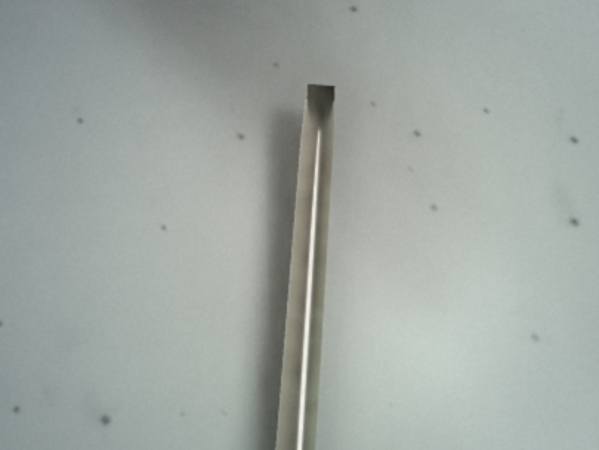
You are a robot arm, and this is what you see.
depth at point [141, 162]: 0.14 meters.
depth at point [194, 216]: 0.13 meters.
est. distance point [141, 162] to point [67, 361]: 0.03 meters.
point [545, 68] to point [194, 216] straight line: 0.06 meters.
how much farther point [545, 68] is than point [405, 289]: 0.02 meters.
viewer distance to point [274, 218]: 0.13 meters.
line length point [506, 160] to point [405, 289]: 0.03 meters.
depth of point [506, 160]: 0.14 meters.
